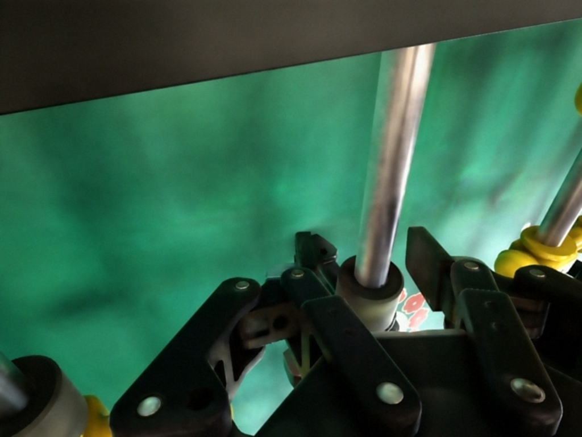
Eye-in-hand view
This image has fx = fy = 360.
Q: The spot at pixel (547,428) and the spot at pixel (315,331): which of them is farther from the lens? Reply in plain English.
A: Comparing how far the spot at pixel (547,428) and the spot at pixel (315,331) are from the camera, the farther is the spot at pixel (315,331).
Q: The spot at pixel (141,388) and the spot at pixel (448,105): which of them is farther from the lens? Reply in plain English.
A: Comparing how far the spot at pixel (141,388) and the spot at pixel (448,105) are from the camera, the farther is the spot at pixel (448,105).
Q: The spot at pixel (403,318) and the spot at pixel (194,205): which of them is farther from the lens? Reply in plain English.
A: Comparing how far the spot at pixel (403,318) and the spot at pixel (194,205) are from the camera, the farther is the spot at pixel (403,318).
